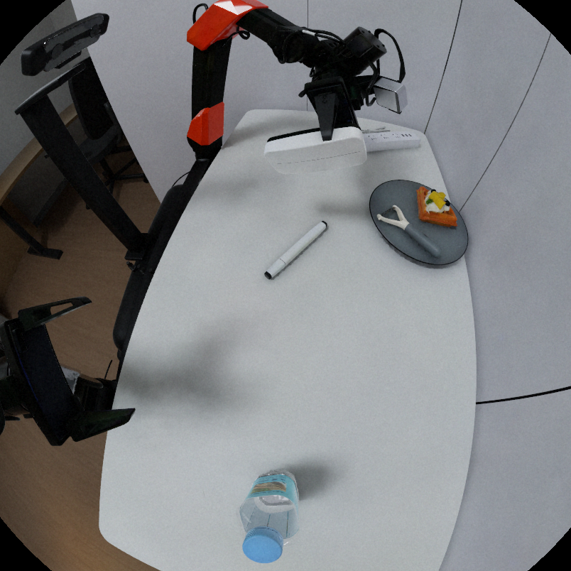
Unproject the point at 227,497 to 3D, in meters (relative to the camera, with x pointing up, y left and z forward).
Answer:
(-0.301, 0.084, 0.265)

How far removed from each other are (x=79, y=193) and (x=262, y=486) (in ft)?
1.66

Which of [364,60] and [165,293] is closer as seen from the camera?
[364,60]

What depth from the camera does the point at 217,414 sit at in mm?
324

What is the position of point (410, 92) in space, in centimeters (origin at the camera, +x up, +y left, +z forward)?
(58.9, -37.6, 54.6)

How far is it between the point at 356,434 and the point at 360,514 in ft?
0.43

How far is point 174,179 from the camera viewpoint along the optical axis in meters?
1.08

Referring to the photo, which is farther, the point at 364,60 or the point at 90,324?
the point at 90,324

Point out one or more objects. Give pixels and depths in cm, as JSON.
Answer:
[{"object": "clear water bottle", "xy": [276, 508], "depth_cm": 16.6}, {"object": "white power strip", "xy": [403, 136], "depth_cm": 57.4}, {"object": "waffle", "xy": [437, 209], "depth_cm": 42.3}]

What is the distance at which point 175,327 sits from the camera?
0.39m

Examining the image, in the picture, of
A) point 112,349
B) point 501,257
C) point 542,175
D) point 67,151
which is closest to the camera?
point 542,175

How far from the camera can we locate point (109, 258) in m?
1.37

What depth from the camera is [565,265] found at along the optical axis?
16.8 centimetres

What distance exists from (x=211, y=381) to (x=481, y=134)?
0.68 m

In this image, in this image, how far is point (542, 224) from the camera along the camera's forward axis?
0.21 meters

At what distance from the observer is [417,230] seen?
0.42m

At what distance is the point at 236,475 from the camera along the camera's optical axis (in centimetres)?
28.2

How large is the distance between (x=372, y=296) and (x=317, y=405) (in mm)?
194
